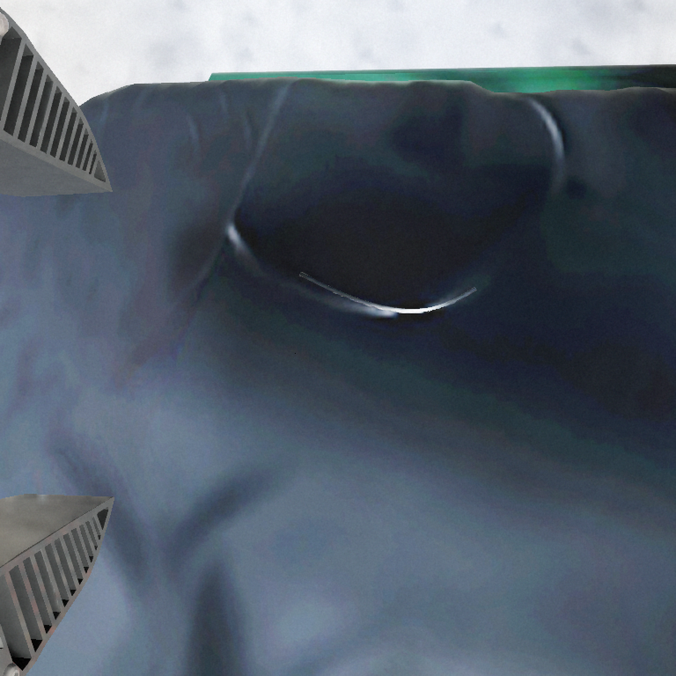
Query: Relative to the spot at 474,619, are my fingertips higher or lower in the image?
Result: higher
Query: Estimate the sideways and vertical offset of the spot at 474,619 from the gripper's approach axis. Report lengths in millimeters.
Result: right: 96 millimeters, then down: 74 millimeters
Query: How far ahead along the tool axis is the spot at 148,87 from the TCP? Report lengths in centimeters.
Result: approximately 7.4 centimeters
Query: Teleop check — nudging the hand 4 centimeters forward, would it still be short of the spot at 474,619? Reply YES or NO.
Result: NO
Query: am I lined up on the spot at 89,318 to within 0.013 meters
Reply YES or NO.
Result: NO
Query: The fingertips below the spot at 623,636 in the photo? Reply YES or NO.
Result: NO
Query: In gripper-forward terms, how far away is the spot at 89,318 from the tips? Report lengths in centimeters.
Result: approximately 4.6 centimeters
